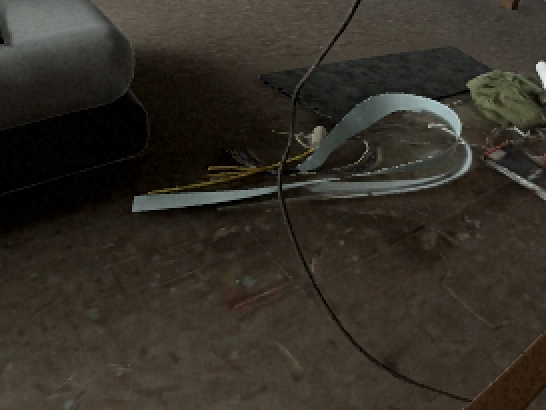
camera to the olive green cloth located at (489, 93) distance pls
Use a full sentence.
Looking through the camera, the olive green cloth located at (489, 93) is about 0.816 m away.

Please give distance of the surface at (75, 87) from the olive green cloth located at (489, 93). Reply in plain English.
Straight-line distance, the surface at (75, 87) to the olive green cloth located at (489, 93): 0.714 m.

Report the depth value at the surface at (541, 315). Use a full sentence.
Looking through the camera, the surface at (541, 315) is about 0.452 m away.

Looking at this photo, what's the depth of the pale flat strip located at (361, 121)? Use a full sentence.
Looking through the camera, the pale flat strip located at (361, 121) is about 0.687 m away.

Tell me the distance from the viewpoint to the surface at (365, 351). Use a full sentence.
Relative to the camera, the surface at (365, 351) sits at a depth of 0.399 m.

